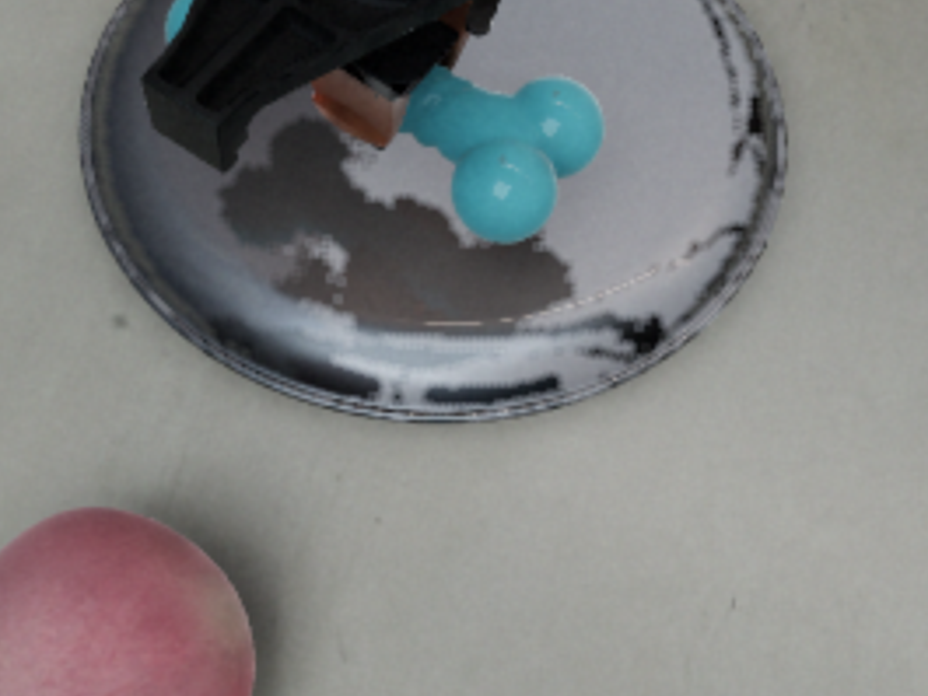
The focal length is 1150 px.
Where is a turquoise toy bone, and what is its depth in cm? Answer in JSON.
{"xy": [442, 110], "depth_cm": 33.4}
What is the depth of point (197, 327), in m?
0.37
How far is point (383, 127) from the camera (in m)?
0.33
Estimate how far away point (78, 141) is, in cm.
40.2
